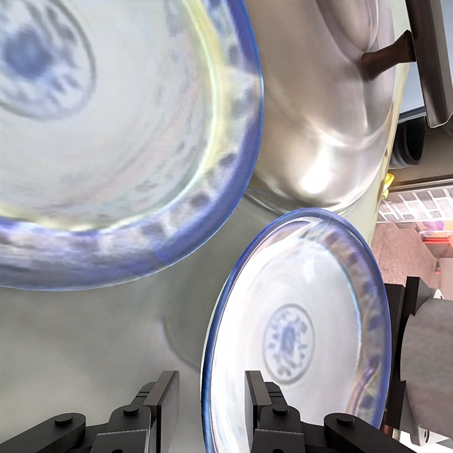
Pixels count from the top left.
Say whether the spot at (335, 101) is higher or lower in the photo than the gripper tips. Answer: Higher
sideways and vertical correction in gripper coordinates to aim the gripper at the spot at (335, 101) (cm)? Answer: right: 8.4, up: 17.1
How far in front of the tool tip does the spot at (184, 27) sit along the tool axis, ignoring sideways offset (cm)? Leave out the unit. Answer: 0.9
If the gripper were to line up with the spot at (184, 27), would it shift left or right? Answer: left
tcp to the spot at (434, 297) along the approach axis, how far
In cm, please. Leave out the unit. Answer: 27.3
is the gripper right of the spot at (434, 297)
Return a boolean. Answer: False
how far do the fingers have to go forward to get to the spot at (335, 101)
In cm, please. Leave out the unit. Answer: 7.8
